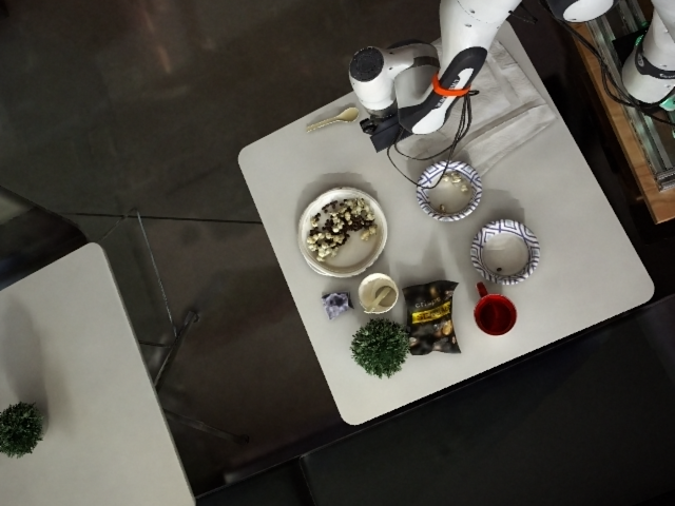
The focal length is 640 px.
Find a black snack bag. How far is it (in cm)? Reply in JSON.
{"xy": [426, 302], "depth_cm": 147.3}
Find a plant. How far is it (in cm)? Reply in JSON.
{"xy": [22, 426], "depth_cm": 158.8}
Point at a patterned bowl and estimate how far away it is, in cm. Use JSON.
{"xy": [454, 206], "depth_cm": 152.4}
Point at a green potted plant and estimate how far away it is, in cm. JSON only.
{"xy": [372, 344], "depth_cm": 141.3}
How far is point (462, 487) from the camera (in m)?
1.651
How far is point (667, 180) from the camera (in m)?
1.412
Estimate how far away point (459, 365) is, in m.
1.468
